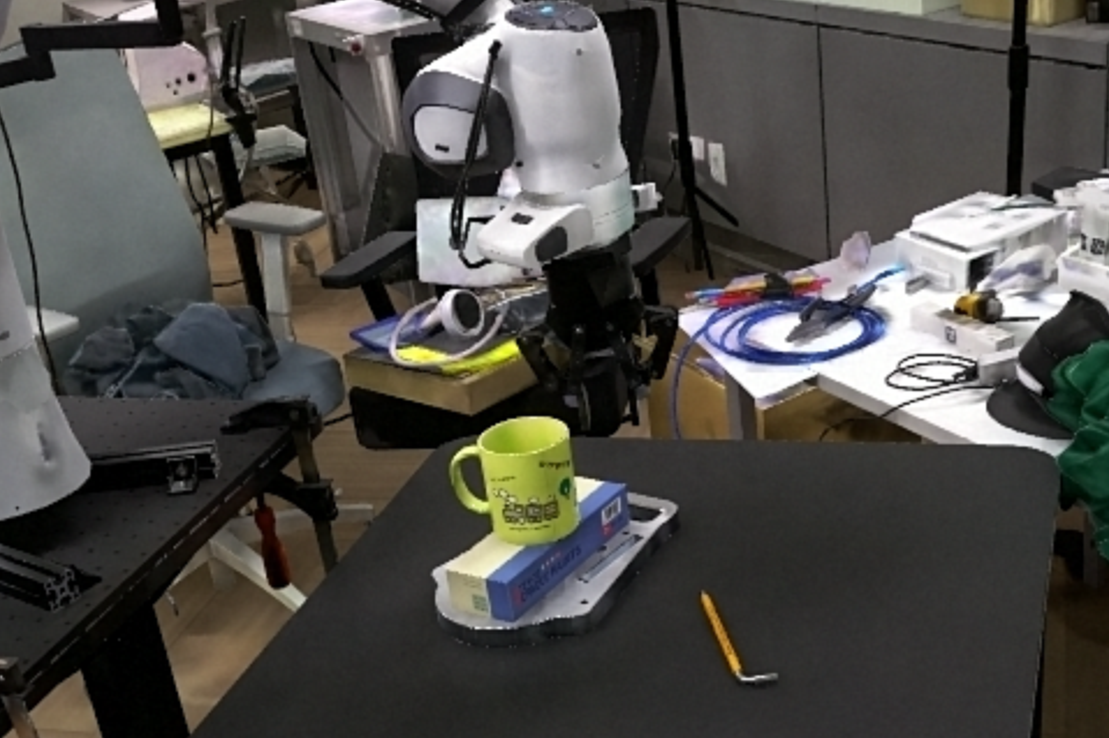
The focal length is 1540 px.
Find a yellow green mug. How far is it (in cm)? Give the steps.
Location: (517, 484)
Endpoints: (505, 421), (521, 545)
Apparent size = √((521 − 505)² + (545 − 421)²) = 125 px
Physical size ≈ 12.3 cm
Depth = focal length × physical size / apparent size = 1540 × 12.3 / 125 = 151.5 cm
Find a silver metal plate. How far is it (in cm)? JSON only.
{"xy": [584, 604], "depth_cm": 142.3}
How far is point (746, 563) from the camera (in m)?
1.486
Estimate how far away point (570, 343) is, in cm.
130.1
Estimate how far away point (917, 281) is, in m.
2.103
